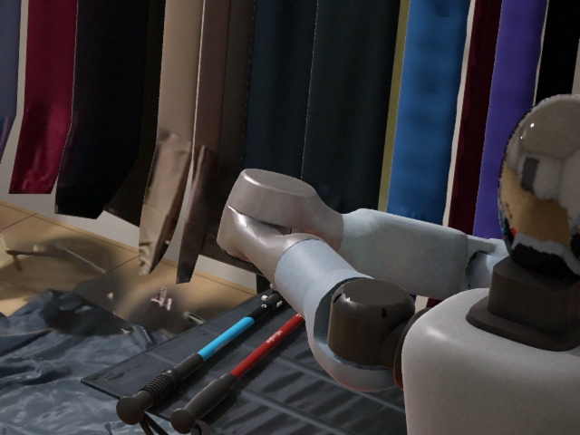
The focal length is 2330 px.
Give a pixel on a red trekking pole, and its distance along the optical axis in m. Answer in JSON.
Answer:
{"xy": [203, 405], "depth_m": 3.406}

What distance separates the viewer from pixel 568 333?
2616 millimetres

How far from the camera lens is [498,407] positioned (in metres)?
2.591

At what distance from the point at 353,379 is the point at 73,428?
1688 mm

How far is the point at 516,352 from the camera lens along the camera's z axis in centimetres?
259.1

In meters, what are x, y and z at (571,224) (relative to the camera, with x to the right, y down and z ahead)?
(0.309, 0.007, 2.563)

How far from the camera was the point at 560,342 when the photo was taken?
2.601m

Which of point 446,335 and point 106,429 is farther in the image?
point 106,429

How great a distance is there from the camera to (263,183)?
304.4cm

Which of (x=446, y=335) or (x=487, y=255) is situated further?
(x=487, y=255)

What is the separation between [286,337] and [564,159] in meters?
1.227

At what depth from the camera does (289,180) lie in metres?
3.085

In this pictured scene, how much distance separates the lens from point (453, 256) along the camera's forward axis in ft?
10.296

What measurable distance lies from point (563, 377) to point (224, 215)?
66.7 centimetres

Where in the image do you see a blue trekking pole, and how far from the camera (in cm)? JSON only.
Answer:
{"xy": [162, 389], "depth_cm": 344.4}

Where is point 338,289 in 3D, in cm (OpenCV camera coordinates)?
(5.8, 8.6, 278.8)

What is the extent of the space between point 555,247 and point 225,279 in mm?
2520

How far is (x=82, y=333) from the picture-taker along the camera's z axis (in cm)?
474.9

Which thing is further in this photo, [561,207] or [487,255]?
[487,255]
